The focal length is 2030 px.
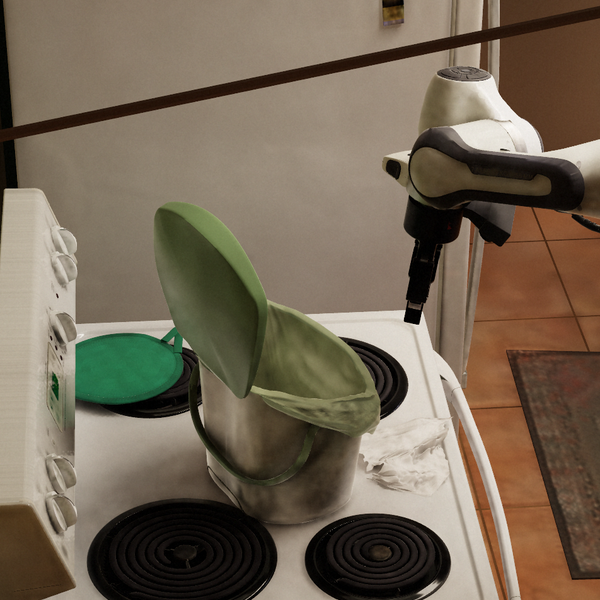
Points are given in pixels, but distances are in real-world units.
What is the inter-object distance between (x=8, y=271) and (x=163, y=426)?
32.3cm

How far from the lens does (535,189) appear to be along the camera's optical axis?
7.744 ft

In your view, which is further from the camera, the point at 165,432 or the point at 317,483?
the point at 165,432

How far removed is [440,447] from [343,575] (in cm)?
32.1

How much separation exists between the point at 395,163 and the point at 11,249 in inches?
22.90

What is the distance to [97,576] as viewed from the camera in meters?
2.631

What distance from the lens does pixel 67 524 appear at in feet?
8.068

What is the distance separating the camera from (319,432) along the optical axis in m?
2.640

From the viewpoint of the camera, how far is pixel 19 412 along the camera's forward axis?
2524 mm

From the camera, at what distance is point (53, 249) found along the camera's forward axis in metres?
2.952

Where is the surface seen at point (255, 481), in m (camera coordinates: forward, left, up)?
(2.667, 0.058, -0.238)

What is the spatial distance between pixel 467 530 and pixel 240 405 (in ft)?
1.165

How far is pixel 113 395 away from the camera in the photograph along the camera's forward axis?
2947 millimetres

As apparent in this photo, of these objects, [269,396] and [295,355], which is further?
[295,355]

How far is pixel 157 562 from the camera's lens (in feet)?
8.675

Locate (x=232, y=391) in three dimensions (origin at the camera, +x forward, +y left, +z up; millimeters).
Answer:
(2593, 86, -117)

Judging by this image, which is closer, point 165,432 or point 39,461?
point 39,461
